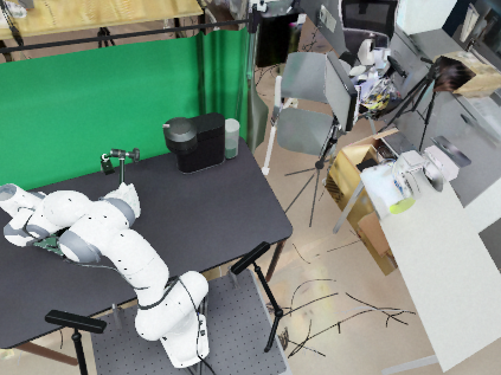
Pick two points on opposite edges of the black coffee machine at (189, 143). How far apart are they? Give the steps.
Actual size: about 27.2 cm
Edge pixels: (169, 150), (224, 132)
Apparent size = sqrt((224 - 169)^2 + (150 - 132)^2) = 58 px
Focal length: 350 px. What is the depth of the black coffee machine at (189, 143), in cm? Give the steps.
Distance = focal length * actual size / apparent size = 350 * 27.2 / 58 = 164.1 cm
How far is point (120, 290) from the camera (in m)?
1.499
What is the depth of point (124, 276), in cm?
100.9
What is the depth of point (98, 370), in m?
1.340
